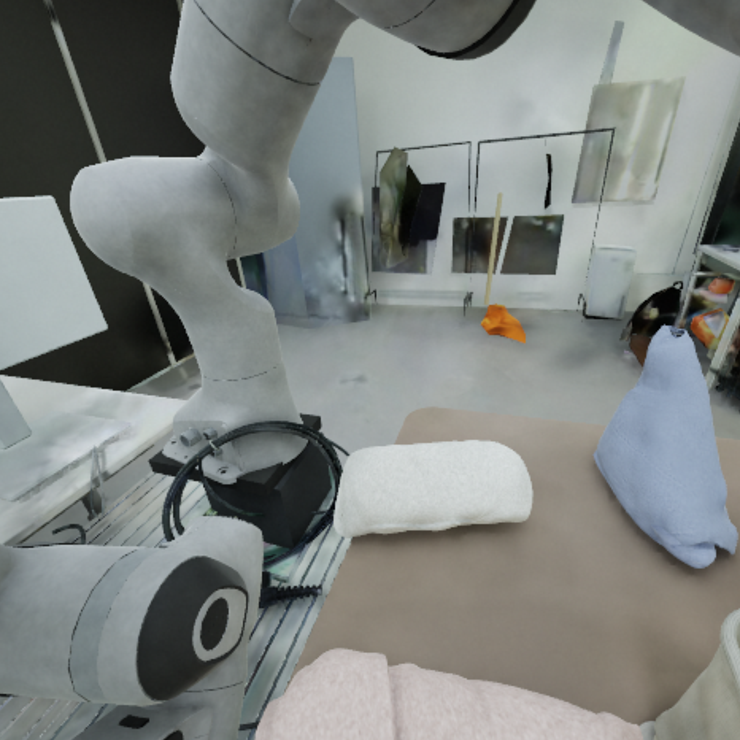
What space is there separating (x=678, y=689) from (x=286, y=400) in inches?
19.43

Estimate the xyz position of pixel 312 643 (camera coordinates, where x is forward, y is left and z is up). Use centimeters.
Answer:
(33.6, 5.2, -25.0)

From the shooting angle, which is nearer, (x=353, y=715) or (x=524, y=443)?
(x=353, y=715)

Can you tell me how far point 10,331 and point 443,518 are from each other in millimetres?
947

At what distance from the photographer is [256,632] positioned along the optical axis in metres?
0.489

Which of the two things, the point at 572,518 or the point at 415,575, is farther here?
the point at 572,518

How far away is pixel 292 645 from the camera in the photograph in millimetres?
472

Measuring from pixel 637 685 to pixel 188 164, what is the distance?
0.621 meters

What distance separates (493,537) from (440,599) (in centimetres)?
9.9

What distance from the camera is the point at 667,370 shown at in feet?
1.425

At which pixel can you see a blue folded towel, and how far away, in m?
[648, 458], 0.419 m

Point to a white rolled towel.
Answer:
[383, 507]

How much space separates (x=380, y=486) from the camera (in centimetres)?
40.4

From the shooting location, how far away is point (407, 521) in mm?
407

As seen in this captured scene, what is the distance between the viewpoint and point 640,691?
0.927 ft

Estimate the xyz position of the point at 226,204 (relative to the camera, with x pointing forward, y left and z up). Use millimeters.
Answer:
(414, 152, 175)

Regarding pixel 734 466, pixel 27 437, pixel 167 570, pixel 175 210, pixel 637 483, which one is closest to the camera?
pixel 167 570

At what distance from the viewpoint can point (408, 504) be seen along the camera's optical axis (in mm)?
401

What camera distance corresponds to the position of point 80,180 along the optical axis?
13.85 inches
